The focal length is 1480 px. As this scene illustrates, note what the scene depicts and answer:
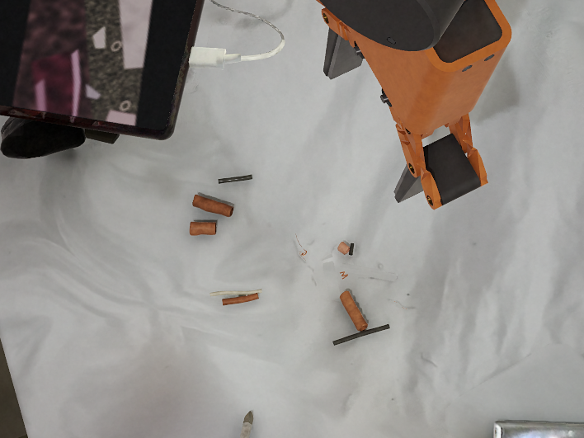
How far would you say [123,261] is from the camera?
97.7 cm

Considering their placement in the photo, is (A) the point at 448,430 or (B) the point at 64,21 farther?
(B) the point at 64,21

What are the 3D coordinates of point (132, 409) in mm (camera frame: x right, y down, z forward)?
(-99, 119, 921)

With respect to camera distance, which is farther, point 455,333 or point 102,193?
point 102,193

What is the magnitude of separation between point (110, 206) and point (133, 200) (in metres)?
0.02

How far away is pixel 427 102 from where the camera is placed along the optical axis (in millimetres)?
674

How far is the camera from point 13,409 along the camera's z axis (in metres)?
1.71

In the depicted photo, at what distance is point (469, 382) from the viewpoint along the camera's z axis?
3.000 ft

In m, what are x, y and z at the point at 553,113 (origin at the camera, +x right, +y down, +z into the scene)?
(0.179, -0.072, 1.014)

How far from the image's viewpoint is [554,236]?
0.96 metres

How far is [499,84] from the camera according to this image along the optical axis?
102.9cm

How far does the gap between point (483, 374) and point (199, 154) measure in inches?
9.90

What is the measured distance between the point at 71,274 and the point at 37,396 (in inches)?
3.48

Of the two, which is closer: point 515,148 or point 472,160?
point 472,160

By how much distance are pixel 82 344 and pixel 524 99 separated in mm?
345

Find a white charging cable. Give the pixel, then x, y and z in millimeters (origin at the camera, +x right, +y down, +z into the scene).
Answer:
(245, 58), at (-30, -103, 947)

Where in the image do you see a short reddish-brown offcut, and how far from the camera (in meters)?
(199, 230), 0.977 meters

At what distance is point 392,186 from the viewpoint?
99.2cm

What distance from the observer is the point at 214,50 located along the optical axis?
94.7cm
